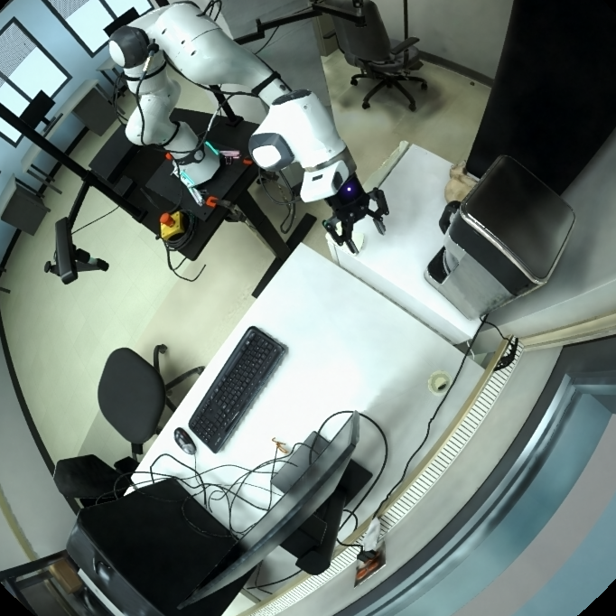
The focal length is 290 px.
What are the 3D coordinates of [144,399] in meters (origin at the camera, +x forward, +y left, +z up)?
(1.255, 0.823, -0.472)

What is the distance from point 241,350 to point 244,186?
1.877 feet

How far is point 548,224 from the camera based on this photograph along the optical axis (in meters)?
0.366

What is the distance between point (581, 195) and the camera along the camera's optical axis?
0.454m

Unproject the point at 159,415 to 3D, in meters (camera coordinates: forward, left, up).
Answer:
(1.265, 0.749, -0.549)

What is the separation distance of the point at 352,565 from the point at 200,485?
0.594 metres

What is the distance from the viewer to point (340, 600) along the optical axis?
0.468 metres

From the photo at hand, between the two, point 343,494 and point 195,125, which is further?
point 195,125

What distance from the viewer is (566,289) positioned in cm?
39.3

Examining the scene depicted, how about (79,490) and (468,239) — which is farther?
(79,490)

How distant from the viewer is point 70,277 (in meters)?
0.427

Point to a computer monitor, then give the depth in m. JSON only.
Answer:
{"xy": [311, 490], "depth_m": 0.350}

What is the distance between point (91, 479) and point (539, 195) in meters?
1.780

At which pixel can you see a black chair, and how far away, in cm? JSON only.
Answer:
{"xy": [136, 398], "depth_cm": 126.6}

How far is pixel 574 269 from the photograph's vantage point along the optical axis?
38.7 cm

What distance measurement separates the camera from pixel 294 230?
172.5cm

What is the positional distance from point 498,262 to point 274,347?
2.263 ft

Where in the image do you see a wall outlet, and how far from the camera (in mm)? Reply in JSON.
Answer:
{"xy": [368, 566], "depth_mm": 524}

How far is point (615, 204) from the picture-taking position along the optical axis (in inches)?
11.20

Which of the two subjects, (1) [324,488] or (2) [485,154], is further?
(2) [485,154]

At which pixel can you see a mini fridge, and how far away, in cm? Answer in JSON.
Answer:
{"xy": [384, 171], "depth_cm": 84.5}

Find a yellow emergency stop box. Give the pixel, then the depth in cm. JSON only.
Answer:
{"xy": [173, 223], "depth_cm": 88.9}

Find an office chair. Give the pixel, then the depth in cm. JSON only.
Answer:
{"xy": [374, 38], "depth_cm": 113.6}
